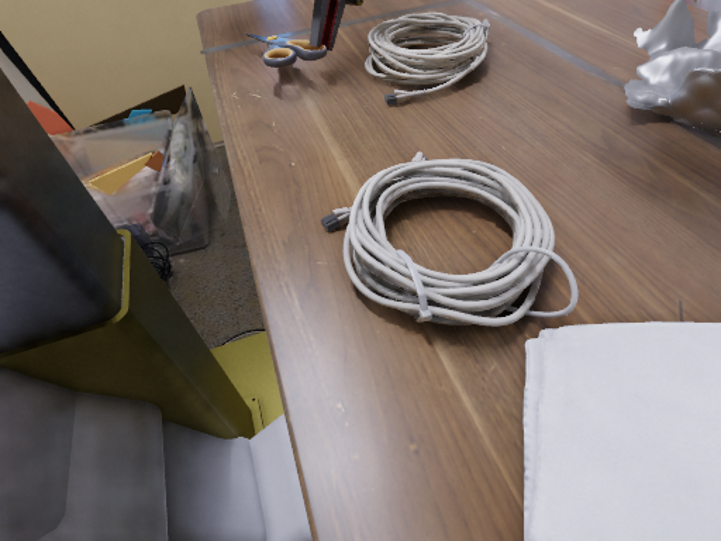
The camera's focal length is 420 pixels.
The distance from the camera to the spot at pixel (x=182, y=457) comes out to 53.7 cm.
The distance from the camera to the white coiled cable at pixel (x=424, y=66) comes out to 52.0 cm.
The distance from the camera to the grey scissors at pixel (x=280, y=51) comes out to 54.3 cm.
The distance from the camera to the spot at pixel (x=459, y=334) comes out to 29.3 cm.
The distance from the camera to the spot at pixel (x=379, y=437) comes out to 25.0 cm.
